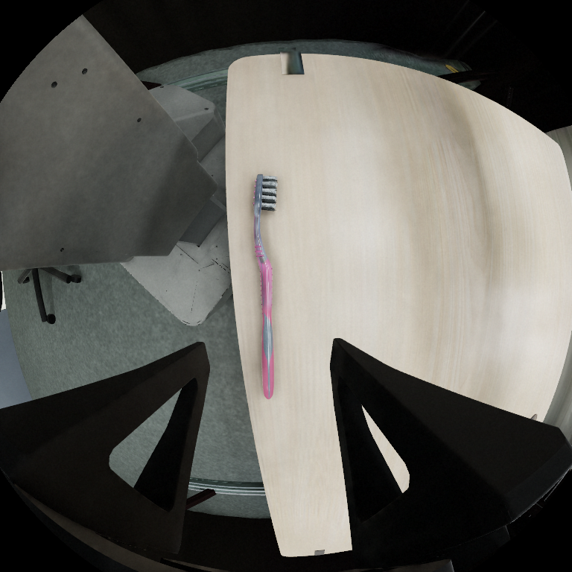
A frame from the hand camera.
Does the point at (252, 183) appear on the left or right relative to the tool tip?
left
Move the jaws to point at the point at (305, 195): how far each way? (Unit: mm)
right 22, then up 57
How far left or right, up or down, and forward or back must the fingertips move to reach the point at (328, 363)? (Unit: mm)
right 43, then down 76, then forward 80
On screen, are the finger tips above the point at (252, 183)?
no
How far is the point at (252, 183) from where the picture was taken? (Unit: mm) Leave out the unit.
172
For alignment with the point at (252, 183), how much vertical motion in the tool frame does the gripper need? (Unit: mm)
up 67
